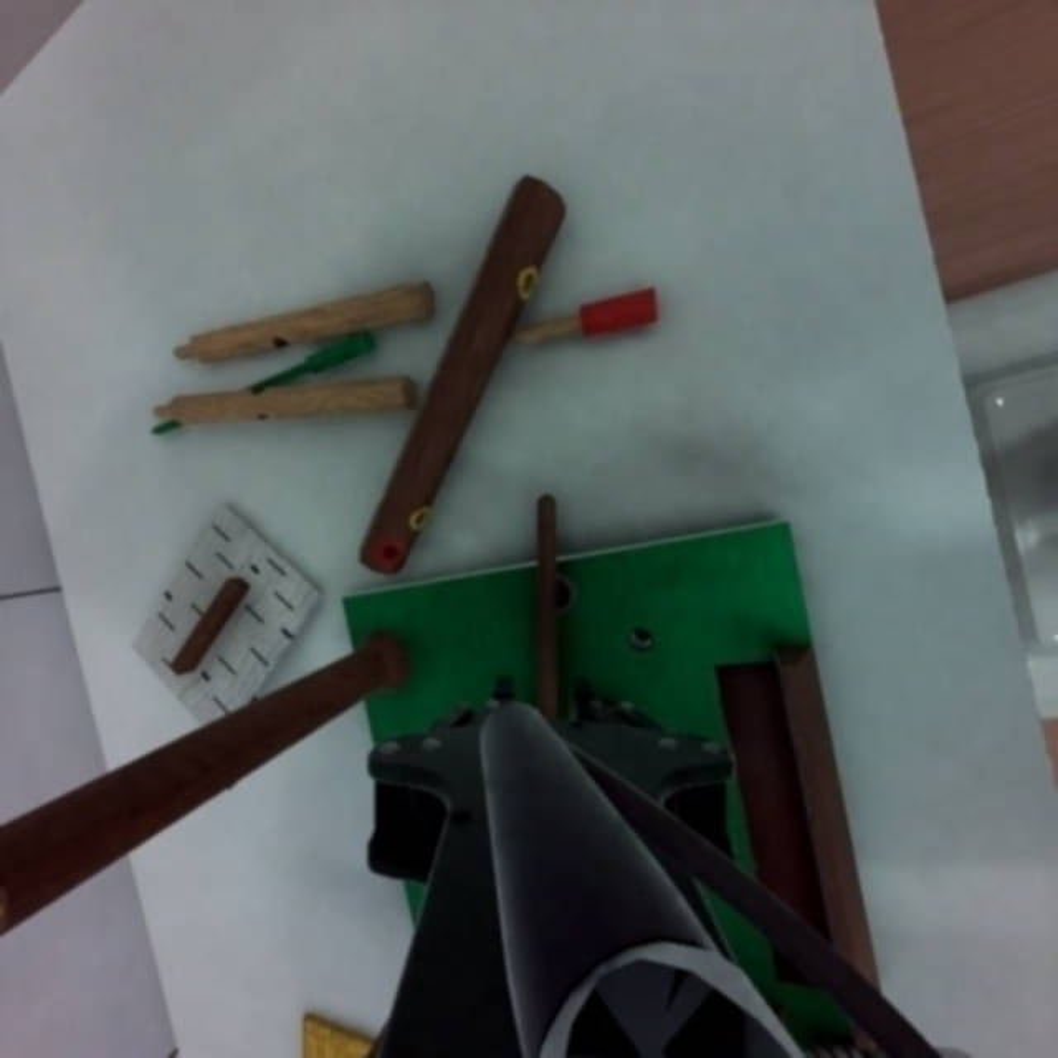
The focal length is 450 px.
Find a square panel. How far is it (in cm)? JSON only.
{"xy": [242, 579], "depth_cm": 28.7}
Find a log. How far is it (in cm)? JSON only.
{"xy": [488, 318], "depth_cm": 20.1}
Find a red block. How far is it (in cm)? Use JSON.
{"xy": [592, 313], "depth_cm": 19.4}
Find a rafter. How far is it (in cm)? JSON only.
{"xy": [288, 326], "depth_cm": 25.2}
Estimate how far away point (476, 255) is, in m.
0.224
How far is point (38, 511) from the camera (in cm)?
37.2
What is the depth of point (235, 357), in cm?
28.6
